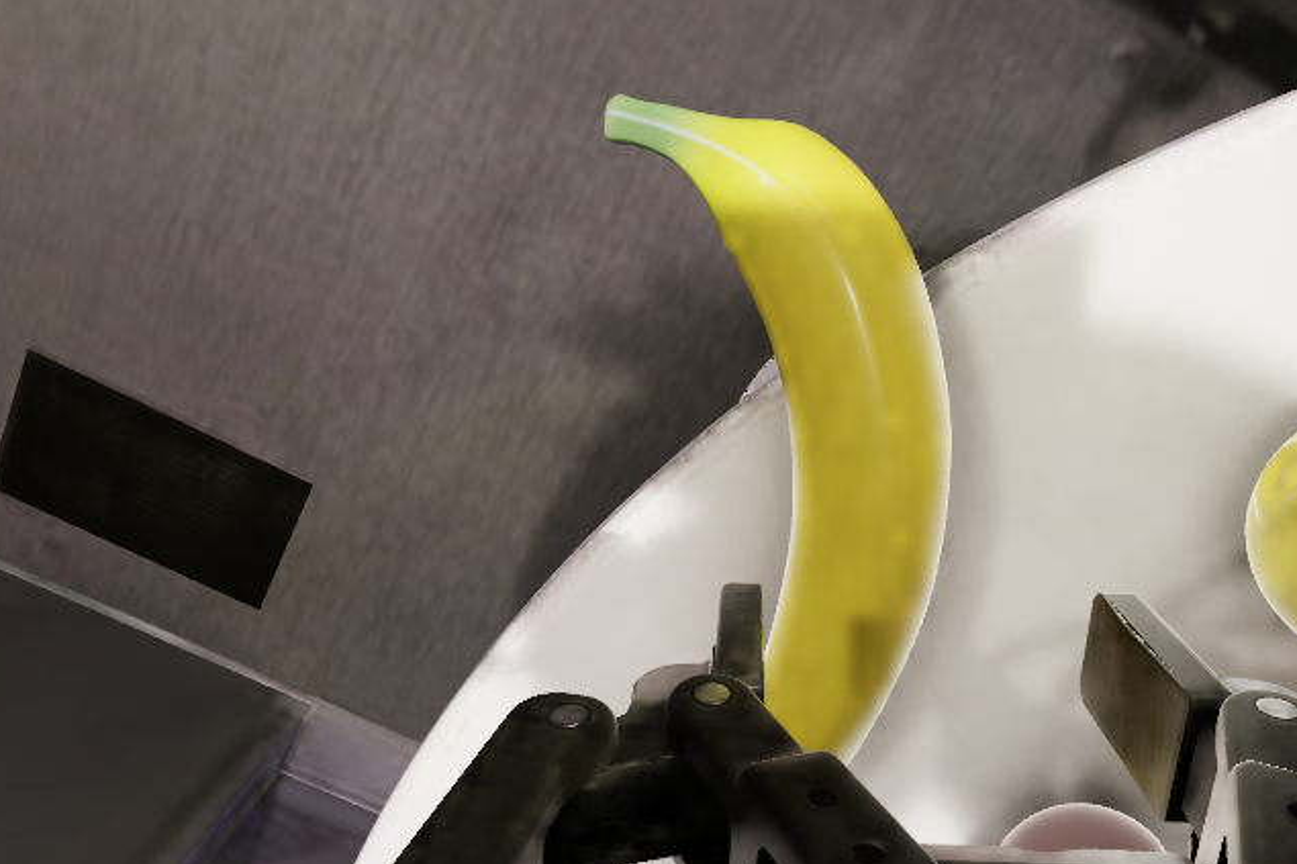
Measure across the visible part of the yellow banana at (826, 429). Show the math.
Actual span ≈ 12.9 cm
Endpoints: (739, 118), (896, 678)
Span in the image = √((896 − 739)² + (678 − 118)²) = 582 px
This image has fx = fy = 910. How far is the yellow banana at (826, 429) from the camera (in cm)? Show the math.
Distance = focal length × actual span / span in the image = 910 × 12.9 / 582 = 20.2 cm
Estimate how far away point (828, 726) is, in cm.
22.2
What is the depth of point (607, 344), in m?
1.278
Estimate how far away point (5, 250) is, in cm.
126.8
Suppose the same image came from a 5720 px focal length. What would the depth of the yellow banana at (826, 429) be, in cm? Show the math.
Distance = focal length × actual span / span in the image = 5720 × 12.9 / 582 = 126.8 cm
